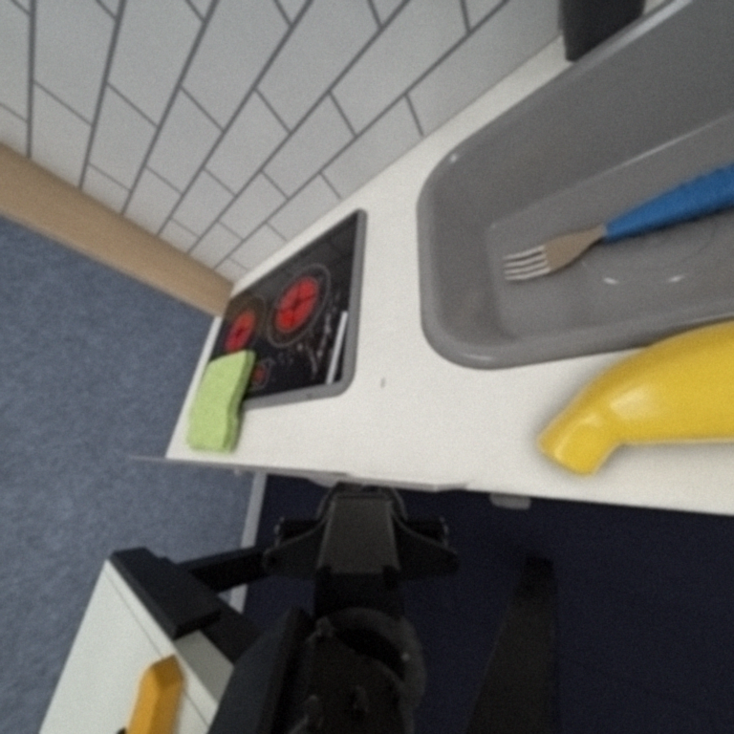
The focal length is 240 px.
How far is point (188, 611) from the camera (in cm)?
19.3
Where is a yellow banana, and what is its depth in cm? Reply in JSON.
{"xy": [663, 376], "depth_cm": 6.4}
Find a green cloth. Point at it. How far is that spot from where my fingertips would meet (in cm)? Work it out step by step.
Where the fingertips would meet: pixel (362, 493), depth ≈ 19.1 cm
Green cloth: pixel (212, 396), depth ≈ 26.7 cm
Forward = object depth − fingertip depth = 26.7 − 19.1 = 7.6 cm
Right of the fingertips ≈ -17.0 cm
Down from the fingertips ≈ -6.8 cm
Distance = √(forward² + right² + down²) = √(7.6² + (-17.0)² + (-6.8)²) = 19.8 cm
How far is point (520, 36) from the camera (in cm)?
17.0
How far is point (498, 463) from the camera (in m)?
0.104
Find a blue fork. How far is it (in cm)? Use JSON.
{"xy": [696, 195], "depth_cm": 12.5}
